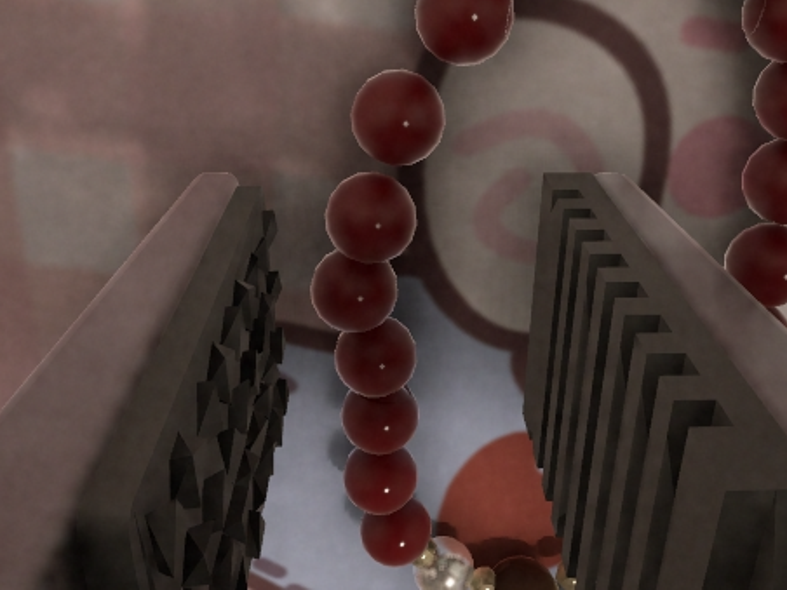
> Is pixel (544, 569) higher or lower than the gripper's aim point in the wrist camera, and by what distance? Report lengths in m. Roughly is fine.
Looking through the wrist camera, the vertical separation between the gripper's forward line and pixel (544, 569) is 0.04m down.
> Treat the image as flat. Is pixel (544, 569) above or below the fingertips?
Pixel (544, 569) appears below the fingertips in the image.
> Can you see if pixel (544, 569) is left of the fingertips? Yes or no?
no
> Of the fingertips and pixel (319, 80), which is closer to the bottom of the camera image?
The fingertips are closer to the bottom edge than pixel (319, 80).
